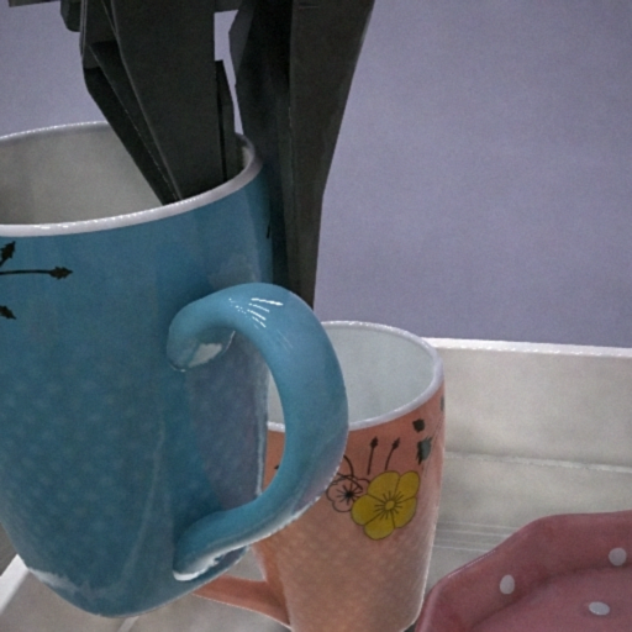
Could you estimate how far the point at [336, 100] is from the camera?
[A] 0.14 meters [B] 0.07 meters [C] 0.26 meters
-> [C] 0.26 meters
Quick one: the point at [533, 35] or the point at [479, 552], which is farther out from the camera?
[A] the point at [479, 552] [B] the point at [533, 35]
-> [B] the point at [533, 35]
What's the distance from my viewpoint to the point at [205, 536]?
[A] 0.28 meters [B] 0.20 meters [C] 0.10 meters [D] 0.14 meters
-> [A] 0.28 meters
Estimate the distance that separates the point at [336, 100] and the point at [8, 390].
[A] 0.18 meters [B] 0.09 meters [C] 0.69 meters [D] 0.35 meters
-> [B] 0.09 meters
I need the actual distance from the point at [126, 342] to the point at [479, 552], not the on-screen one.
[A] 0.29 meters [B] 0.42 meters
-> [A] 0.29 meters
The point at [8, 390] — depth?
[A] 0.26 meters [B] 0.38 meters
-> [A] 0.26 meters
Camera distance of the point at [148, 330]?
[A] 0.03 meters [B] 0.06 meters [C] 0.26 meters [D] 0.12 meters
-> [C] 0.26 meters
